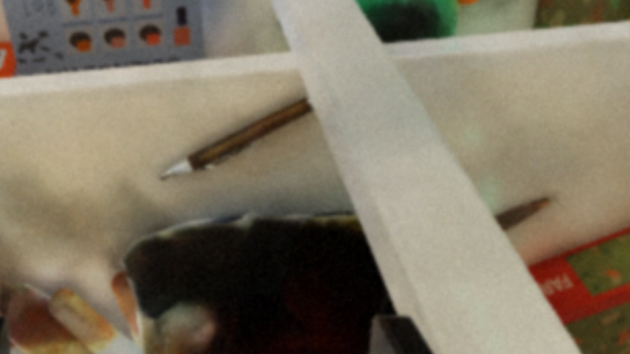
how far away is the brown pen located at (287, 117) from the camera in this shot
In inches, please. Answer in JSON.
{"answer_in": 18.0}
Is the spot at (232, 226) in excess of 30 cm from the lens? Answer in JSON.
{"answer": true}
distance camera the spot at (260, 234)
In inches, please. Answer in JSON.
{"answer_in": 18.9}
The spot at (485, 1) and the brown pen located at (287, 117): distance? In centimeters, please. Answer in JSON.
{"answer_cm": 41.8}
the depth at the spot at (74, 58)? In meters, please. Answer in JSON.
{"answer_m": 0.647}
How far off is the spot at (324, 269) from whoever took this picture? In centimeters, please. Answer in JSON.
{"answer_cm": 47.1}
